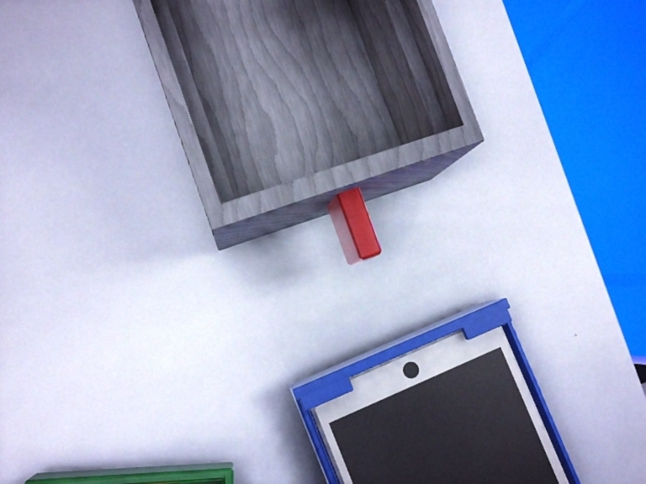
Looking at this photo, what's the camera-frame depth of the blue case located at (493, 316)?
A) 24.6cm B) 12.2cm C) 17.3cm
C)
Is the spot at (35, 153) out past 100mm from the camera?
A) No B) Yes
B)
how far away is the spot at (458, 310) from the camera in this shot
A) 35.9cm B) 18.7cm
B)
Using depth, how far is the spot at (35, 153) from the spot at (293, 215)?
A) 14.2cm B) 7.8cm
B)
